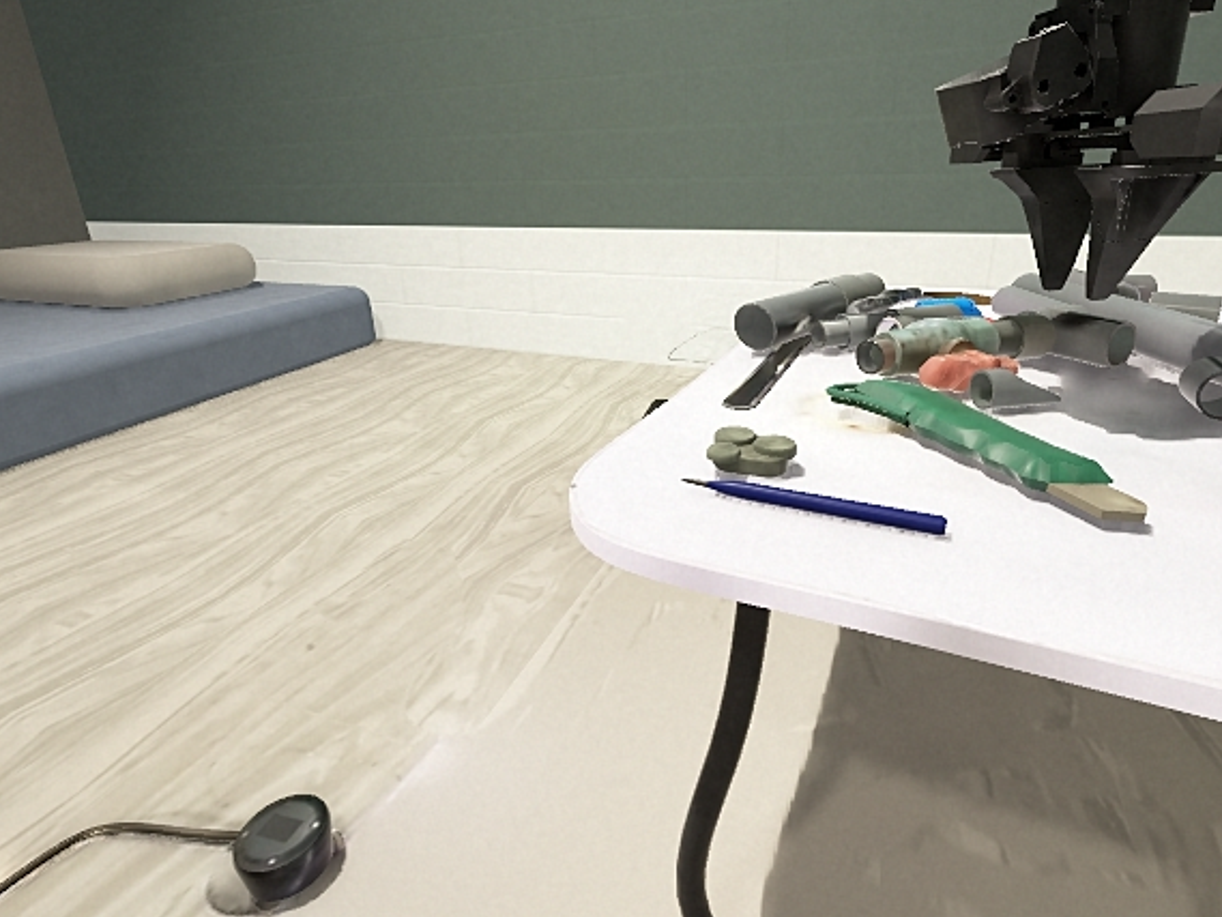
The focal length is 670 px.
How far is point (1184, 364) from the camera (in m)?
0.433
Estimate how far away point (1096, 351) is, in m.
0.452
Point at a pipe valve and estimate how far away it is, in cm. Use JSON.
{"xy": [922, 346], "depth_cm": 42.4}
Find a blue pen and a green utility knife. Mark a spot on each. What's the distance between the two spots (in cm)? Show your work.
Blue pen: at (810, 501), depth ≈ 27.6 cm
Green utility knife: at (958, 426), depth ≈ 32.0 cm
Difference across the image ≈ 8.8 cm
Depth difference = 32.0 - 27.6 = 4.4 cm
Straight-line distance = √(difference across the image² + depth difference²) = √(8.8² + 4.4²) = 9.8 cm
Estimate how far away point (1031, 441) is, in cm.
29.9
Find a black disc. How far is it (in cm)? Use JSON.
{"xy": [301, 842], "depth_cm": 41.2}
